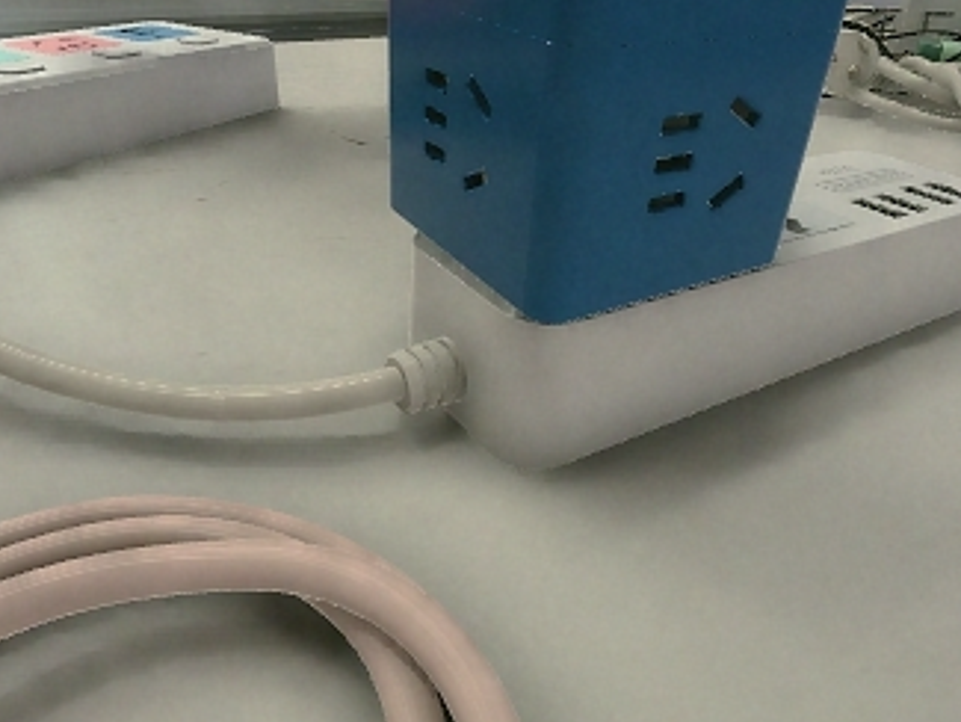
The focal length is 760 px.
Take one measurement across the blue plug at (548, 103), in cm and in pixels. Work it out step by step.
Real size ≈ 7.7 cm
Opposite edges: (387, 103), (818, 103)
Apparent size = 818 − 387 = 431 px
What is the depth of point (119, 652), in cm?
10.4
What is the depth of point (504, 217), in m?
0.123
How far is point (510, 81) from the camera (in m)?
0.112
